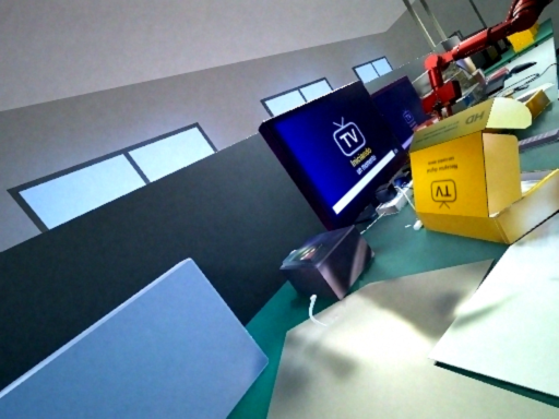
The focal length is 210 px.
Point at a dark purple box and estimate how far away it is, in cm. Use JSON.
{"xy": [324, 273], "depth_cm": 55.8}
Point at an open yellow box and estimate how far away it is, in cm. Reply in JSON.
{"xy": [480, 164], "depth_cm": 40.9}
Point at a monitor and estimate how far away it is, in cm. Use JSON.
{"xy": [343, 174], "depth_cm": 85.6}
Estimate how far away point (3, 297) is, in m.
0.533
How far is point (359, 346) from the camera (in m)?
0.411
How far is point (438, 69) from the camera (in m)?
0.961
